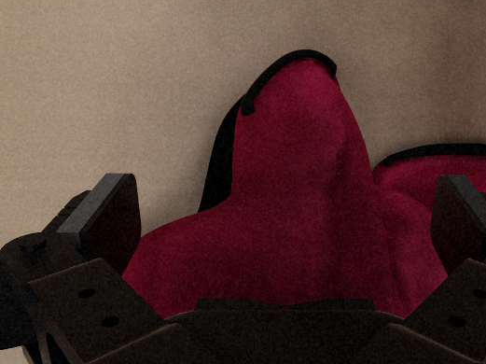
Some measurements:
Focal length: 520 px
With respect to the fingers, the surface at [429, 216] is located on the right.
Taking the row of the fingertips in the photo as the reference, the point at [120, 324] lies below it.
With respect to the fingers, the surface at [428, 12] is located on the right.
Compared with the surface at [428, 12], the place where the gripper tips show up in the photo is lower.
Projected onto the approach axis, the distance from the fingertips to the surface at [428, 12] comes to 9 cm.
